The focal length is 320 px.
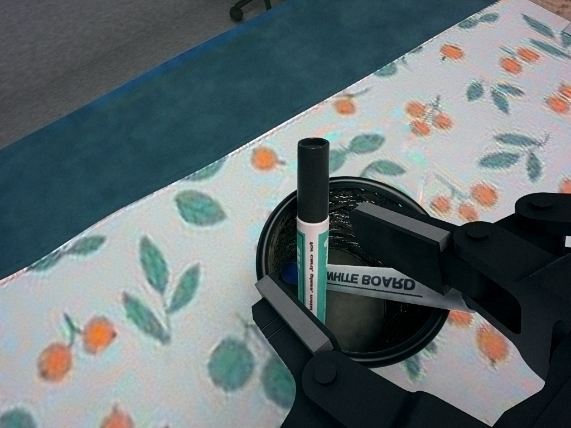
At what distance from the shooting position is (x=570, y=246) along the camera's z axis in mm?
254

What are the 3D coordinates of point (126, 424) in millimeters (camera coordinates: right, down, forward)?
(-97, 129, 199)

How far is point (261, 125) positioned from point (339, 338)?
19.7 centimetres

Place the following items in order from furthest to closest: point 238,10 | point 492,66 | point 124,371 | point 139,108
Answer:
point 238,10, point 492,66, point 139,108, point 124,371

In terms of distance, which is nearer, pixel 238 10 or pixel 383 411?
pixel 383 411

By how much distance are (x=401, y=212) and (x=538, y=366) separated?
5.6 cm

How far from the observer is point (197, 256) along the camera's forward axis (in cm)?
24.7

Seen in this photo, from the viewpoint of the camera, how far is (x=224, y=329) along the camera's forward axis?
0.224 m

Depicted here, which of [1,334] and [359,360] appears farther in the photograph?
[1,334]

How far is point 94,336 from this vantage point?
22.1 centimetres

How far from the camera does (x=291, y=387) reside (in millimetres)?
209

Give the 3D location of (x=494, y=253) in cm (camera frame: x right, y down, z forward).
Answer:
(5.2, 1.0, 8.1)

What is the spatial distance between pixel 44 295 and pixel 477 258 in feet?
0.893

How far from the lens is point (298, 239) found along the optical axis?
0.165 m

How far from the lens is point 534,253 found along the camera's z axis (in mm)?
77

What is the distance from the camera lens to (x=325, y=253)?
16.7cm

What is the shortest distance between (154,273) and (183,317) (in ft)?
0.132
